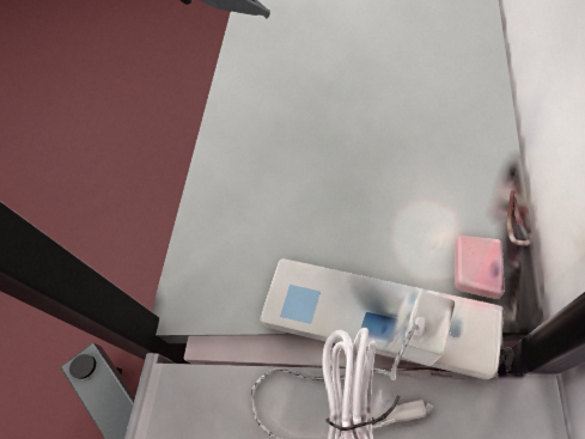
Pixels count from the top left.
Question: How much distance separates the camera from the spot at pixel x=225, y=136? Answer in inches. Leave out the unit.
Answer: 21.3

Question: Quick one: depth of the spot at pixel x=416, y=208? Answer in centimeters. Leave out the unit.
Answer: 45.1

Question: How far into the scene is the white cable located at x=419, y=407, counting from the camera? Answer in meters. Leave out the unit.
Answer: 0.342

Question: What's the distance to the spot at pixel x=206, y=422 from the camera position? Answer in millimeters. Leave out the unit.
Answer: 372

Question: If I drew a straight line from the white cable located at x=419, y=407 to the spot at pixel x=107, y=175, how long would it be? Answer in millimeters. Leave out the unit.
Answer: 1416

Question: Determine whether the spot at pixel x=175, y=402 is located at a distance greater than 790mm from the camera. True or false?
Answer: False

